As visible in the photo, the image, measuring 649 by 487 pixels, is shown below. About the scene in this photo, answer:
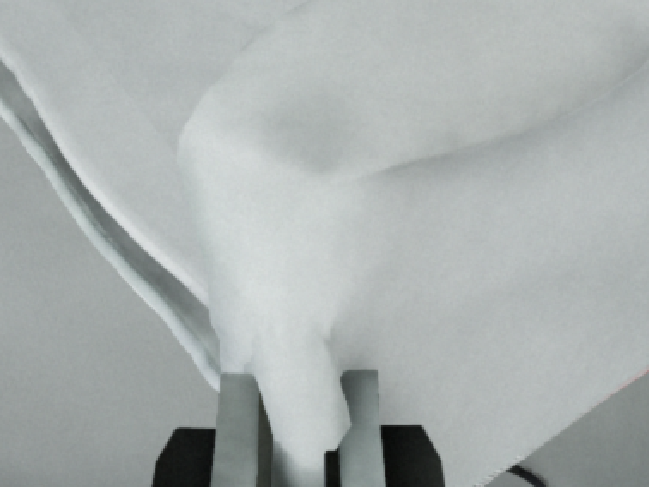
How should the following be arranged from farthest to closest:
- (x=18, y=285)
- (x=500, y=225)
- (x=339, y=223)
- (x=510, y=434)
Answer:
(x=18, y=285)
(x=510, y=434)
(x=500, y=225)
(x=339, y=223)

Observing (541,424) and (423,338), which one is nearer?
(423,338)

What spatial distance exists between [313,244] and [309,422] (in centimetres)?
2.0

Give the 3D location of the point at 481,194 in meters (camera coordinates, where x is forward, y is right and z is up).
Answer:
(0.142, 0.021, 0.006)

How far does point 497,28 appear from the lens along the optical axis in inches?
4.99

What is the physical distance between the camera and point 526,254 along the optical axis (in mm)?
154

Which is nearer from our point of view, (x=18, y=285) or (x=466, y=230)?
(x=466, y=230)

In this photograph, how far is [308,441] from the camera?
0.396ft

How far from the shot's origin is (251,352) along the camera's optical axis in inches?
5.17

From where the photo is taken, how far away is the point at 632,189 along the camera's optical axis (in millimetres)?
164

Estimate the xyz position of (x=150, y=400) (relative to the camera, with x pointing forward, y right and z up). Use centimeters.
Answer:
(70.2, -11.4, -10.2)

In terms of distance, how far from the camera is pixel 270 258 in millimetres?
126

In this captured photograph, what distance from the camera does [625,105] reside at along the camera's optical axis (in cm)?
15.4

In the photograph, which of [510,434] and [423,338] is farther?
[510,434]

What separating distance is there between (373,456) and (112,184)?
0.125m

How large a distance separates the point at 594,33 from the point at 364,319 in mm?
44

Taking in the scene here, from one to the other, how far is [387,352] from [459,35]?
0.135 feet

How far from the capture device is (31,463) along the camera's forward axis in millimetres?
733

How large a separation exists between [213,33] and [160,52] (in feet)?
0.061

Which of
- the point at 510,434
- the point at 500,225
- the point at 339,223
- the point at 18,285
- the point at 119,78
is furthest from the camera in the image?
the point at 18,285

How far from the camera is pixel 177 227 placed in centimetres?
22.1

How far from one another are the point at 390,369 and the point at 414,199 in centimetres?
2.4

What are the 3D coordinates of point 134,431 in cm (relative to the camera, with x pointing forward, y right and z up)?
(71.9, -12.7, -12.6)
